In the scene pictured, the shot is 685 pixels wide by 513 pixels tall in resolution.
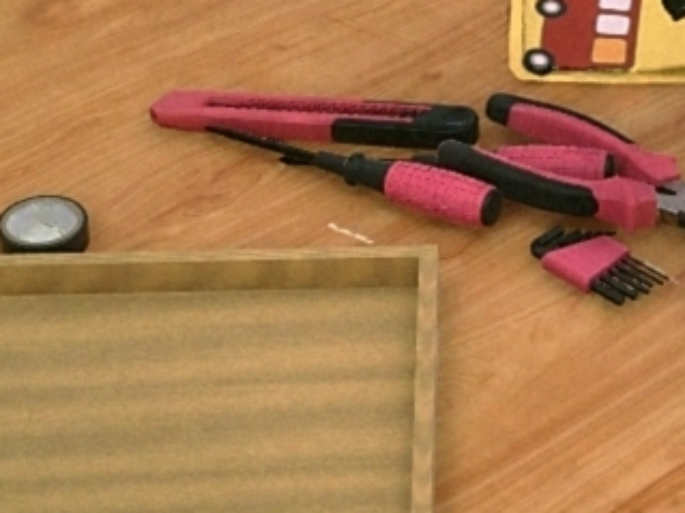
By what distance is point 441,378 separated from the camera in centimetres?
141.5

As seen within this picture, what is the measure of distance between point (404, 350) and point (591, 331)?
85 mm

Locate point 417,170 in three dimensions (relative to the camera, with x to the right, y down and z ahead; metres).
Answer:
(0.035, -0.040, 1.505)

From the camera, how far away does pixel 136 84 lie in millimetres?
1616

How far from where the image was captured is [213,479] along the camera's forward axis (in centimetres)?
135.7

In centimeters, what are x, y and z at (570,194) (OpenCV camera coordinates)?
(10.4, -2.9, 148.5)

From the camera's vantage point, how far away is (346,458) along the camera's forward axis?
53.68 inches

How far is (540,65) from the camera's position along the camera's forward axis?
1597mm

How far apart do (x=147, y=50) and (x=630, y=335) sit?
337 mm

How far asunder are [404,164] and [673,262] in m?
0.14

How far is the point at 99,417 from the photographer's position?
1395 mm

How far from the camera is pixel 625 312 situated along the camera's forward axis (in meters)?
1.45

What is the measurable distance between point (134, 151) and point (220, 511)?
28.1 centimetres

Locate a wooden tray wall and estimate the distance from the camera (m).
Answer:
(426, 503), 1.311 m

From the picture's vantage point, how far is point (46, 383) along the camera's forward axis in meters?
1.42
